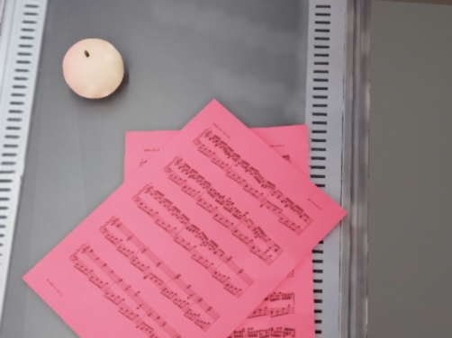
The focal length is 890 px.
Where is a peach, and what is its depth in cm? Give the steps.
Position in the image: (93, 57)
Endpoints: (63, 68), (123, 68)
Apparent span = 123 - 63 = 60 px
Physical span ≈ 6.7 cm
Distance = focal length × physical span / apparent span = 890 × 6.7 / 60 = 99.4 cm
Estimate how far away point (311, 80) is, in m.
1.044
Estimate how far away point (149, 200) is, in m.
0.998
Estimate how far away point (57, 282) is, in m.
0.969
